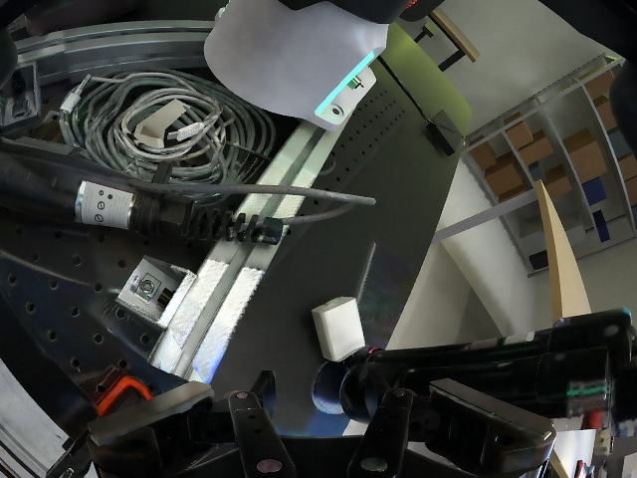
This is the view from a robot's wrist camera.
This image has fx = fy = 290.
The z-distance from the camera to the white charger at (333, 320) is 23.7 centimetres.
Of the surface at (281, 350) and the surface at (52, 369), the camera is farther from the surface at (281, 350).
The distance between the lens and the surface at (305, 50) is 18.4 centimetres.
